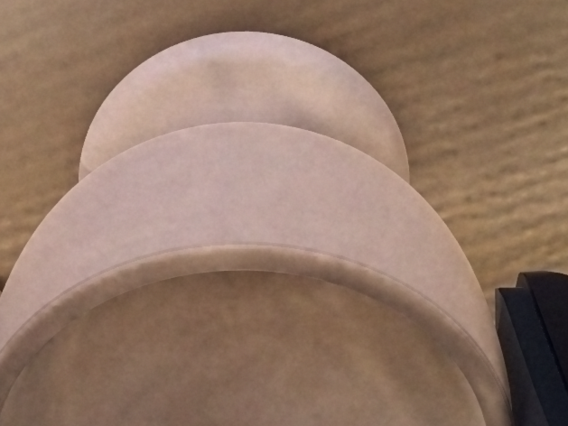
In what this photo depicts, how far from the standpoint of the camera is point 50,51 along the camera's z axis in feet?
0.535

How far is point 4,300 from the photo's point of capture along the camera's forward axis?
0.093 metres

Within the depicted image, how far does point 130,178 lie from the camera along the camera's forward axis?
93 mm

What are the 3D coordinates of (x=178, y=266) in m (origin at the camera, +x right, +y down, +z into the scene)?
(-0.008, 0.004, 0.082)

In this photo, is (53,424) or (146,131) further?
(146,131)

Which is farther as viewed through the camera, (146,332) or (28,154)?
(28,154)

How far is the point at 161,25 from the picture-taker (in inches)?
6.36

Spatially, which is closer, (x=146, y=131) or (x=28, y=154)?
(x=146, y=131)

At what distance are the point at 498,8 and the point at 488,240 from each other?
40 mm

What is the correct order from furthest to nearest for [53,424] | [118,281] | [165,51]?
[165,51], [53,424], [118,281]

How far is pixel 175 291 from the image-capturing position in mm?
121

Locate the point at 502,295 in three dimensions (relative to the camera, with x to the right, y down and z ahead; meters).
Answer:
(0.020, 0.008, 0.100)

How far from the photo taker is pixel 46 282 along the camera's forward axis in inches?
3.41

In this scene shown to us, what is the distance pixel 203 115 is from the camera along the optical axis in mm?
130

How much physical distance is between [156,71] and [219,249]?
54 millimetres

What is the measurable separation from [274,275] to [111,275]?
43mm

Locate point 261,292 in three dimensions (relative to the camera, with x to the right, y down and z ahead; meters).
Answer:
(-0.003, 0.009, 0.124)

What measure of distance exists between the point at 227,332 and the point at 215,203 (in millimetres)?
41

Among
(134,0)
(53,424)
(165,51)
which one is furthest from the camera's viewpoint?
(134,0)

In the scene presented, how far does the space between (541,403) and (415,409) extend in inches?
1.05

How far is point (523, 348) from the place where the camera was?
9.2 cm

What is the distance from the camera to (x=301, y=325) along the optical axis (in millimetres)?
123
